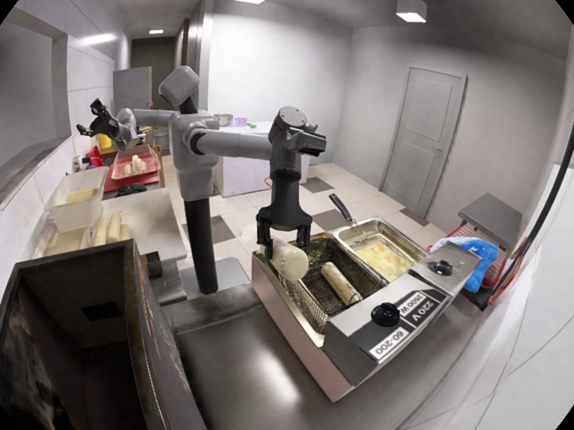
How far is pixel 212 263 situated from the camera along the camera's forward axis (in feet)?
4.227

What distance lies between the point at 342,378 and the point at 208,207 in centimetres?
95.4

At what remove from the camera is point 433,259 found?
53.4 cm

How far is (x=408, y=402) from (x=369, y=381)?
12.6cm

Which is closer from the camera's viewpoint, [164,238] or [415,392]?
[415,392]

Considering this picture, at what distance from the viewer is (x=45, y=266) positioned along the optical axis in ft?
0.856

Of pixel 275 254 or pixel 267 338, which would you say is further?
pixel 267 338

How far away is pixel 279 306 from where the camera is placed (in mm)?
554

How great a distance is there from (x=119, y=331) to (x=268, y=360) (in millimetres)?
389

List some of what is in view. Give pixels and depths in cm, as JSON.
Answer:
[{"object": "pale roll", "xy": [111, 236], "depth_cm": 66.2}, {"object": "tray", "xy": [152, 163], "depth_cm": 128.9}, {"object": "fryer basket", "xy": [374, 271], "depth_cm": 55.4}]

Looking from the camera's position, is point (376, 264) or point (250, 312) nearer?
point (250, 312)

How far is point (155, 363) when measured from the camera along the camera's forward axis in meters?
0.228

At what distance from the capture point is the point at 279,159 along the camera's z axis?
1.320 feet

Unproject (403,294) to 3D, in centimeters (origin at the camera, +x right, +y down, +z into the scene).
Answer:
(24.0, 16.5, 43.2)

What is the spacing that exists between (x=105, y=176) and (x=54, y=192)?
0.782 feet

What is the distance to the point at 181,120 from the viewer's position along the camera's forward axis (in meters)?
0.779

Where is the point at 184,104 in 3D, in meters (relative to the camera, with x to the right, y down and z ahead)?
(-0.408, -0.443, 0.816)

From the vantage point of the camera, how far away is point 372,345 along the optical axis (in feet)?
1.056
